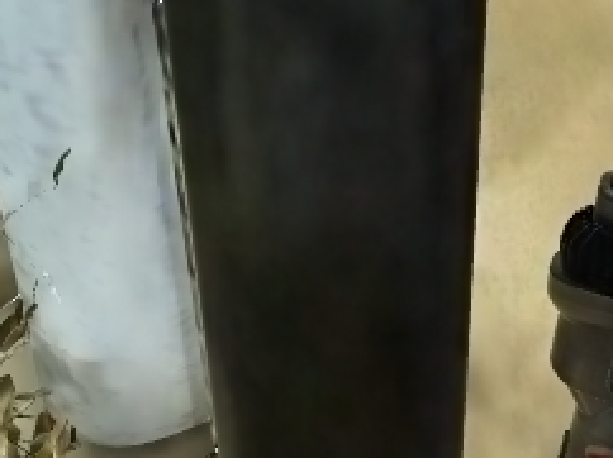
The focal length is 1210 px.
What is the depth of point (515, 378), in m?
0.517
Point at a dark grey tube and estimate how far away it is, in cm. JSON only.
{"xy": [343, 127], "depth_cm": 12.3}
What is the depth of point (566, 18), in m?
0.692
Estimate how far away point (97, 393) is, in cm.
45.7
